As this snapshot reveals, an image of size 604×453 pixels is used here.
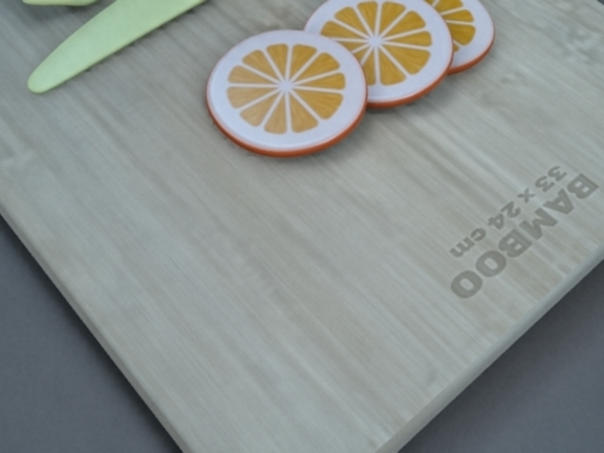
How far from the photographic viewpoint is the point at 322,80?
0.789 ft

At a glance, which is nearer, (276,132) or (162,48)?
(276,132)

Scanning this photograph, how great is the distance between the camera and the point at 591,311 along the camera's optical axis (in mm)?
225

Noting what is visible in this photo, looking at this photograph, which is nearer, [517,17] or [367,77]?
[367,77]

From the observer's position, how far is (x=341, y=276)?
0.21m

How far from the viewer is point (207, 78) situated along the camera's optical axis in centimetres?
25.1

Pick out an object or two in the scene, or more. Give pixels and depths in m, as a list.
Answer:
- toy knife [117,25]: 0.259 m

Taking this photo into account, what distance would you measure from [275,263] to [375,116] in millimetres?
70

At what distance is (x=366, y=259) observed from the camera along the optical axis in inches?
8.27

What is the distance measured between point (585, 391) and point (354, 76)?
126mm

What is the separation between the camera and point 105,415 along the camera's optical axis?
201 millimetres

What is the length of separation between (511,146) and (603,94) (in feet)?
0.15

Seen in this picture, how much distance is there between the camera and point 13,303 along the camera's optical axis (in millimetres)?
222

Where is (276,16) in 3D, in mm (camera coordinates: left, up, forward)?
(10, 82, 272)

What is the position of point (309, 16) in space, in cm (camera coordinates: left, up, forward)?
(-0.3, 8.2, 27.2)

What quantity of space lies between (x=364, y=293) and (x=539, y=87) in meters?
0.11

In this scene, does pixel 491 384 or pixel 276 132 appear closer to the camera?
pixel 491 384

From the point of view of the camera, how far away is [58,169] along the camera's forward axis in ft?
0.73
